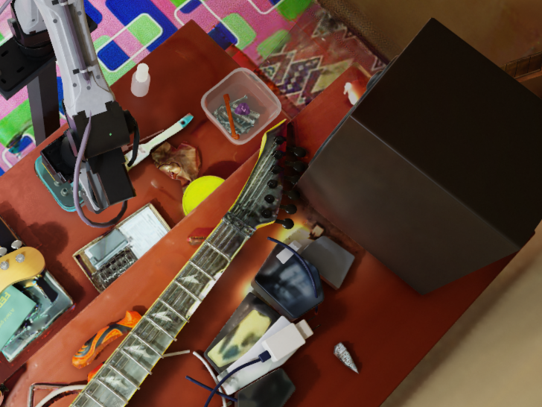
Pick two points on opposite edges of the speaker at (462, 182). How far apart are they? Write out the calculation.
True size ≈ 22.6 cm
Opposite edges: (355, 102), (531, 234)
Apparent size = √((531 − 355)² + (234 − 102)²) = 220 px
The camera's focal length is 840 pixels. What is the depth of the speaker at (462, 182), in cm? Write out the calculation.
Depth = focal length × true size ÷ apparent size = 840 × 22.6 ÷ 220 = 86.3 cm
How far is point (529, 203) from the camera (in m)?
0.88
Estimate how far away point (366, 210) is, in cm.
103.1
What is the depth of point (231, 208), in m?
1.07
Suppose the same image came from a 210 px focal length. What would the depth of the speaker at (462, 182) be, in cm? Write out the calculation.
Depth = focal length × true size ÷ apparent size = 210 × 22.6 ÷ 220 = 21.6 cm
